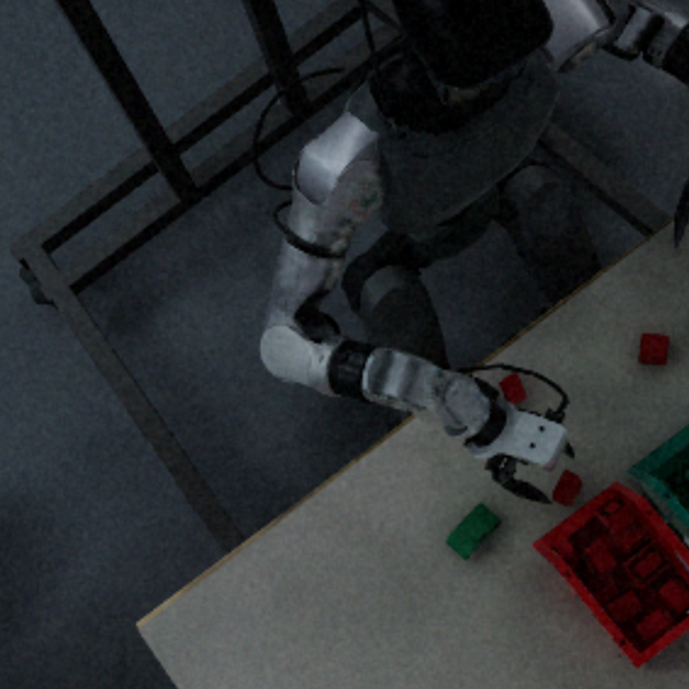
<question>Would you say the red bin @ column 546, row 549 or point column 300, row 424 is farther from the camera?
Options: point column 300, row 424 | the red bin @ column 546, row 549</question>
<answer>point column 300, row 424</answer>
<question>what is distance of point column 276, row 490 to the camera
Options: 4.60 m | 1.04 m | 9.67 m | 2.19 m</question>
<answer>2.19 m</answer>
<question>Can you tell how far point column 200, row 495 is from the camera?
Options: 2.08 m | 4.47 m | 20.69 m | 9.62 m</question>
<answer>2.08 m</answer>
<question>Guess how far point column 88, row 137 is from the lens.
Options: 2.55 m | 20.30 m | 10.16 m | 5.09 m</question>
<answer>2.55 m</answer>
<question>Please report the distance between the lens and point column 678, row 600.
Options: 1.21 m | 2.26 m | 4.25 m</question>
<answer>1.21 m</answer>
<question>Who's closer to the camera, point column 305, row 624 or point column 176, row 410?
Options: point column 176, row 410 | point column 305, row 624</question>
<answer>point column 305, row 624</answer>
